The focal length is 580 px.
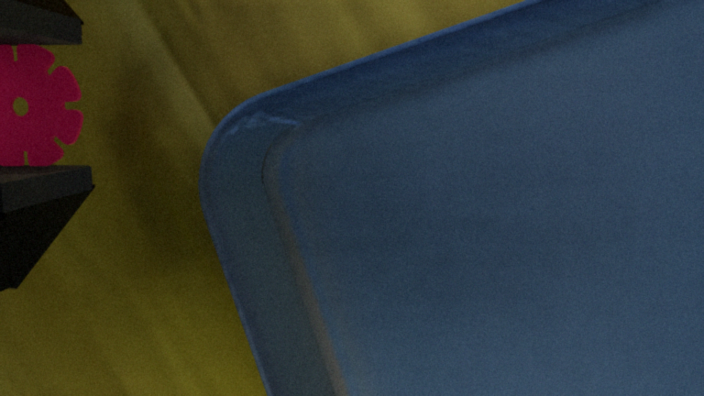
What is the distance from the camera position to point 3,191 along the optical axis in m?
0.118

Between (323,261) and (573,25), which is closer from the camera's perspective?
(573,25)

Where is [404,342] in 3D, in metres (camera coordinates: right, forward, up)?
(0.018, 0.197, -0.049)

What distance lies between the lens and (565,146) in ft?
0.604

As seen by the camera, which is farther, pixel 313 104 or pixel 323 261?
pixel 323 261

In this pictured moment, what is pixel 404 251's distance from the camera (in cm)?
19.3

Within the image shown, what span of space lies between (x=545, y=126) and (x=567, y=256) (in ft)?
0.138

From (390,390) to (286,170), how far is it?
8.3cm

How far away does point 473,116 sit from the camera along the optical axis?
0.186 metres

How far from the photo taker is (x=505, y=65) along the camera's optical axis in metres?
0.183

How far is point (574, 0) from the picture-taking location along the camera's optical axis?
0.151 m

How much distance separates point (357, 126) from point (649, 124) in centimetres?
9.1

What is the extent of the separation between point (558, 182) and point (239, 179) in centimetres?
10.0

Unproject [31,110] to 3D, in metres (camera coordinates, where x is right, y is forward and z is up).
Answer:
(-0.082, 0.149, 0.022)

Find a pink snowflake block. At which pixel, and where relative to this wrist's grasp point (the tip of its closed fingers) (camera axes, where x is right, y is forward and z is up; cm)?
[59, 120], offset (0.7, -0.2, -0.4)

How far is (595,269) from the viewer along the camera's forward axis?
18.8 cm

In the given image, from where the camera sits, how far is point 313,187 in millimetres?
194
